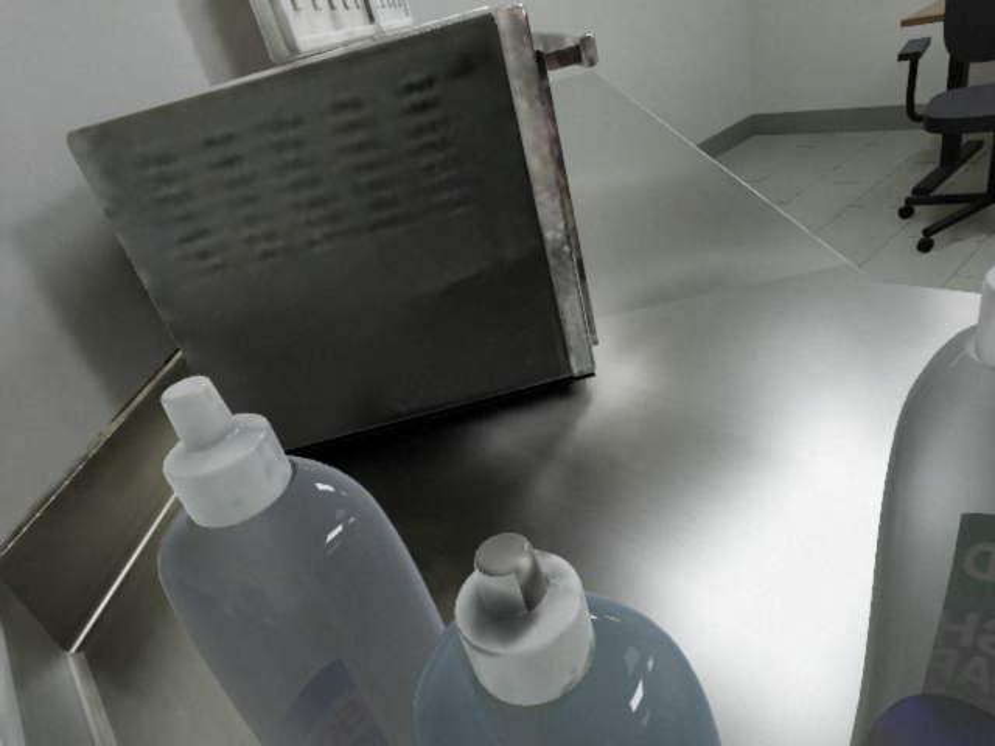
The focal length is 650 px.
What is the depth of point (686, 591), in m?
0.40
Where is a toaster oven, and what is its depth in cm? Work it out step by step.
Position in the image: (279, 187)
Edges: (154, 304), (568, 185)
Size in the image = sqrt((568 - 154)^2 + (304 - 185)^2) = 431 px
Real size: about 35.0 cm
Depth = focal length * real size / size in the image = 650 * 35.0 / 431 = 52.8 cm
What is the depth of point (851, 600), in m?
0.36
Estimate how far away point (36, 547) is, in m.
0.47
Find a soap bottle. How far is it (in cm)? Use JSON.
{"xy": [265, 611], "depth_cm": 15.9}
